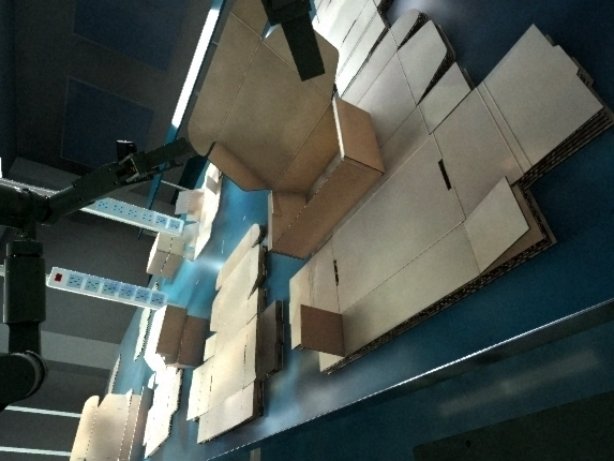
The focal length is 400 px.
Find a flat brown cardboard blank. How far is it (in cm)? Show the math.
Pixel: (387, 285)
Opposite edges: (321, 351), (496, 65)
Span in the image = √((496 − 321)² + (351 − 65)²) = 335 px
Physical span ≈ 30.2 cm
Depth = focal length × physical span ÷ span in the image = 400 × 30.2 ÷ 335 = 36.1 cm
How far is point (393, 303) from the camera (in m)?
0.370
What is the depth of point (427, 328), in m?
0.345
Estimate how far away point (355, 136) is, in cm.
45.3
